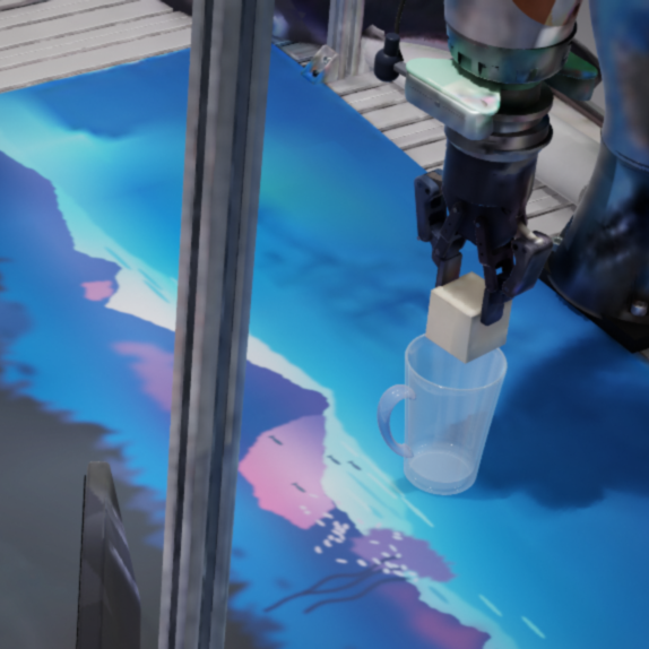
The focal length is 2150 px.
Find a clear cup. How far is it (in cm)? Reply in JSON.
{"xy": [434, 388], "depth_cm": 186.3}
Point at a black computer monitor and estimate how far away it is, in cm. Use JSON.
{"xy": [111, 576], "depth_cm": 119.2}
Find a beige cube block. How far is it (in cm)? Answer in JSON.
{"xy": [455, 337], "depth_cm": 185.2}
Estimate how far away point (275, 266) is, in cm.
222.4
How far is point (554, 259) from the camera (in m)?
2.234
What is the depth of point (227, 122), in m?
1.078
